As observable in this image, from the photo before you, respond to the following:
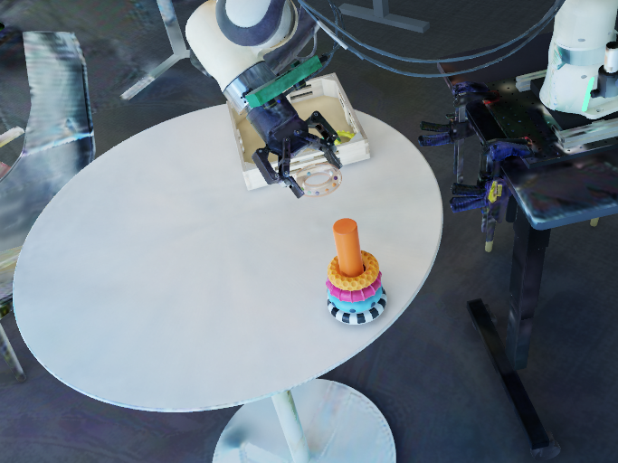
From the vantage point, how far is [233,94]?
1106 millimetres

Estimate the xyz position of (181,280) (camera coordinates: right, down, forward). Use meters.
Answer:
(-0.253, 0.098, 1.329)

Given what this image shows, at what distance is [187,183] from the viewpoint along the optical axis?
155.4 cm

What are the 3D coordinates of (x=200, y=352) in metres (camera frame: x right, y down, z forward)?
(-0.193, 0.215, 1.193)

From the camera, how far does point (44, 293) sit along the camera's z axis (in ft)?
4.48

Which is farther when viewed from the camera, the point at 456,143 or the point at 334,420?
the point at 334,420

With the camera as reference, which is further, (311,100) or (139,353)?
(311,100)

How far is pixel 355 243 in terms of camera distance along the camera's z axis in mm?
1089

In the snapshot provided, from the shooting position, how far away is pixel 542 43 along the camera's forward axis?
1687 mm

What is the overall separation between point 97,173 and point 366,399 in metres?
1.19

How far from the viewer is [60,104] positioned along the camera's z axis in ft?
8.59

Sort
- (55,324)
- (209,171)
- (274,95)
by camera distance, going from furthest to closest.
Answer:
1. (209,171)
2. (55,324)
3. (274,95)

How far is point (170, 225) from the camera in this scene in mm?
1455

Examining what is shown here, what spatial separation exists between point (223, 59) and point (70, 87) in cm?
161.1

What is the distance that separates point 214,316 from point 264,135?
358 millimetres

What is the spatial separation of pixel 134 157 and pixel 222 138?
0.22 metres

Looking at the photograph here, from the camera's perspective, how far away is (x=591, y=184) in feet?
4.31
